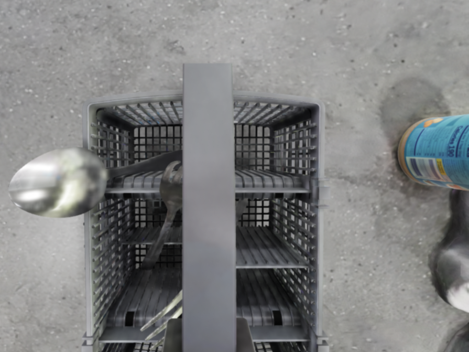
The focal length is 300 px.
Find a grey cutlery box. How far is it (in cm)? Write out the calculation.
Location: (256, 265)
Edge pixels: (83, 215), (323, 216)
Size in the image = sqrt((323 - 83)**2 + (216 - 215)**2) = 240 px
True size ~ 15.1 cm
Depth = focal length * true size / size in the image = 300 * 15.1 / 240 = 18.9 cm
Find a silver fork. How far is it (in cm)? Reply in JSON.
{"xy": [169, 196], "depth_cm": 19.6}
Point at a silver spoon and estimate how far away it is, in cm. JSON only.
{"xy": [47, 184], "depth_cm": 15.7}
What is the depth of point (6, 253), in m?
0.33
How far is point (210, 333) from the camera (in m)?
0.09
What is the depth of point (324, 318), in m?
0.35
